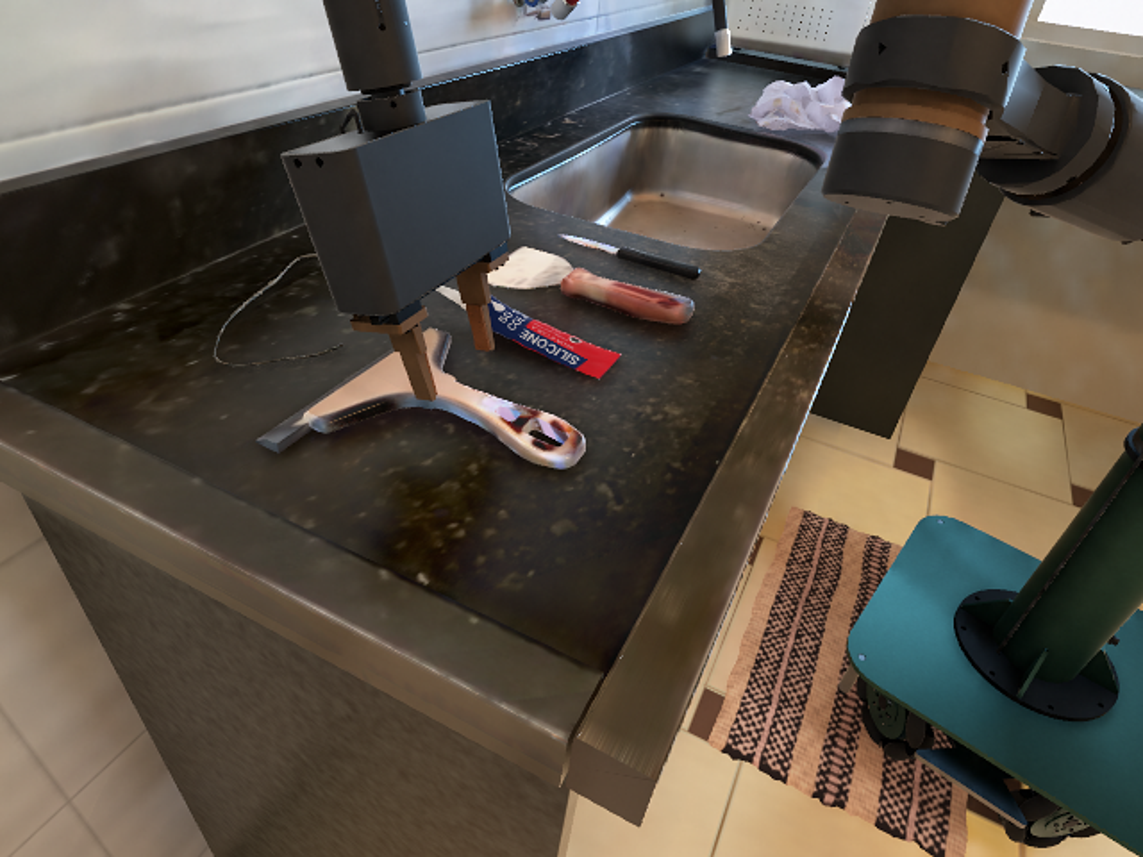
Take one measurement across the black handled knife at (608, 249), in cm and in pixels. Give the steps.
True size ≈ 16.1 cm
Endpoints: (559, 236), (699, 274)
Size in the image = √((699 - 559)² + (274 - 236)²) = 145 px
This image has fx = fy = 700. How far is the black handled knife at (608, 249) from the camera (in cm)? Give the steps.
Distance = focal length × true size / size in the image = 700 × 16.1 / 145 = 77.7 cm
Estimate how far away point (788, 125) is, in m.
1.224
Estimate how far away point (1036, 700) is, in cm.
109.7
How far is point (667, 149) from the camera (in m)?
1.295
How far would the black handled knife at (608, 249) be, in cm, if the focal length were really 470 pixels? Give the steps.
Distance = focal length × true size / size in the image = 470 × 16.1 / 145 = 52.2 cm
